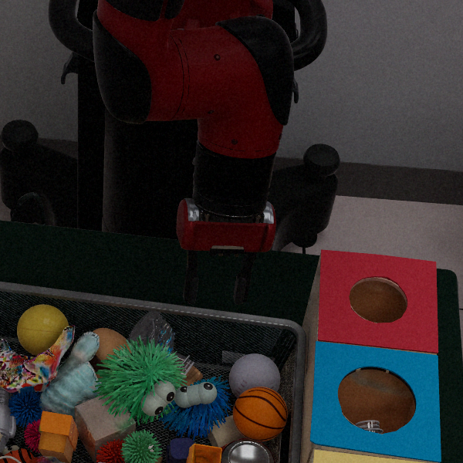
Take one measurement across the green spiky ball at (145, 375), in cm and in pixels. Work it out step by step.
Actual span: about 9.3 cm
Endpoints: (109, 411), (171, 352)
Span in pixels = sqrt((171 - 109)^2 + (411 - 352)^2) = 86 px
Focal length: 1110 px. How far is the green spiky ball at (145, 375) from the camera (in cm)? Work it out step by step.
Depth = focal length * actual span / span in pixels = 1110 * 9.3 / 86 = 120.0 cm
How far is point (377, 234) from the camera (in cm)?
249.9
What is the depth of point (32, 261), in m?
1.410
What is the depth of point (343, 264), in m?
1.241
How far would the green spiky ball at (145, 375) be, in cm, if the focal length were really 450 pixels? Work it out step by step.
Depth = focal length * actual span / span in pixels = 450 * 9.3 / 86 = 48.7 cm
